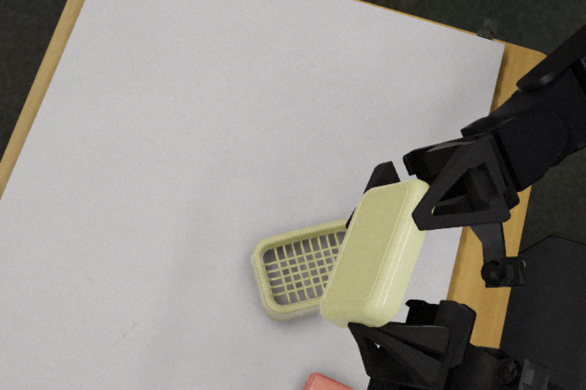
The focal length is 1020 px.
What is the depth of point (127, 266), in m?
1.112
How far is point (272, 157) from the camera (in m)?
1.177
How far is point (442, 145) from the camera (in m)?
0.850
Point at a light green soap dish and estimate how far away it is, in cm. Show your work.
Pixel: (258, 266)
Endpoints: (295, 230), (317, 312)
Size in pixels = sqrt((317 - 295)**2 + (312 - 230)**2) = 85 px
True size ~ 9.2 cm
Depth = focal length * true size / size in pixels = 1020 * 9.2 / 85 = 110.4 cm
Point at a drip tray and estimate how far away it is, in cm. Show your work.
Pixel: (364, 291)
Endpoints: (353, 321), (407, 180)
Size in pixels = sqrt((407 - 353)**2 + (321 - 180)**2) = 151 px
True size ~ 11.8 cm
Depth = focal length * true size / size in pixels = 1020 * 11.8 / 151 = 79.7 cm
